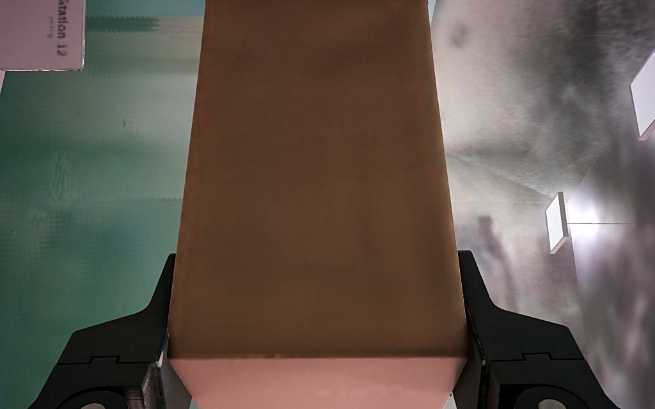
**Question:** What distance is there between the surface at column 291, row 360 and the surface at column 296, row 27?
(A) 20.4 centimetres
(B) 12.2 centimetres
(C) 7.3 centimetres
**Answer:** (C) 7.3 centimetres

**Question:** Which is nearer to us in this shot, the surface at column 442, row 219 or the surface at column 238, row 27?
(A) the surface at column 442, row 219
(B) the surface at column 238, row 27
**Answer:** (A) the surface at column 442, row 219

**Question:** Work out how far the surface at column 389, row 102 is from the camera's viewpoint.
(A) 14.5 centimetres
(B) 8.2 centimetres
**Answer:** (A) 14.5 centimetres

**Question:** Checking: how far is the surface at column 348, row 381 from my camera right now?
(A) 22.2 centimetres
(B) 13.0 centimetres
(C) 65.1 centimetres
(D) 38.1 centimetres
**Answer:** (B) 13.0 centimetres

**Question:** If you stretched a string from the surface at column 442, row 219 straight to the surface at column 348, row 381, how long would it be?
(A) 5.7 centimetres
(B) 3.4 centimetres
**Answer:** (B) 3.4 centimetres

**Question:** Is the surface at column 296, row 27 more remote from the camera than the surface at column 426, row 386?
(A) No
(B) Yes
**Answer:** (B) Yes

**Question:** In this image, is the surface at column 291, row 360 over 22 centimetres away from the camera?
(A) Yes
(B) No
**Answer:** (B) No

